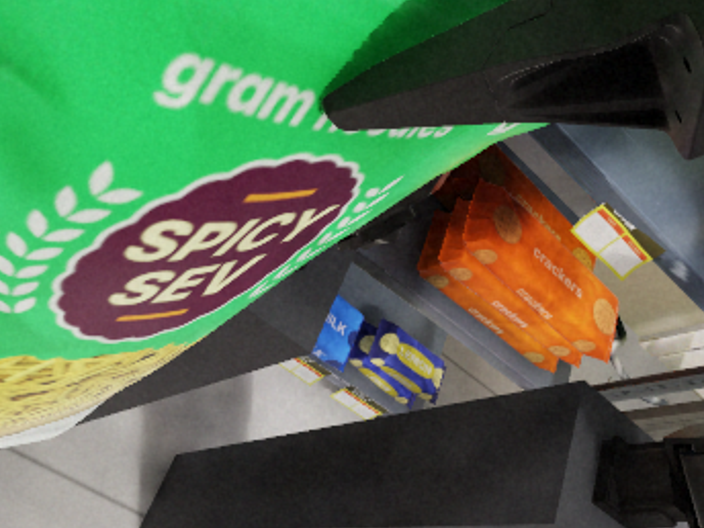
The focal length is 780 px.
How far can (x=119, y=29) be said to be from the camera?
0.13 m

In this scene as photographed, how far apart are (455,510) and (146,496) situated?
2.412ft

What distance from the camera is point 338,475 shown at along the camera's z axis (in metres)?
0.93

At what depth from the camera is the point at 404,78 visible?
152 millimetres

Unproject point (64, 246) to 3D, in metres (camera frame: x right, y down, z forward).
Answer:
(-0.058, -0.003, 0.165)

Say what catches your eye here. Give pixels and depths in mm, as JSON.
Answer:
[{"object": "price tag", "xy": [625, 258], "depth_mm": 891}, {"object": "orange biscuit pack", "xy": [576, 308], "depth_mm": 1111}]

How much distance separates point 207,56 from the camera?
0.14 meters

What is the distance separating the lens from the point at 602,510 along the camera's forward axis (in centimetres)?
67.8

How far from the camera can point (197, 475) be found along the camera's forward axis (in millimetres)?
1238

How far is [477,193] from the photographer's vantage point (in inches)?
42.81

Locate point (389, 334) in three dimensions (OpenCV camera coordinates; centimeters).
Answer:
(7.3, 13.2, 145.2)

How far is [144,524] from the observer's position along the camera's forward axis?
50.40 inches

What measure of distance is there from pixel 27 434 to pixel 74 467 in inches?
40.37

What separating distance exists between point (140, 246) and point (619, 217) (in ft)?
2.52

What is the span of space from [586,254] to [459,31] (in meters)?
1.18
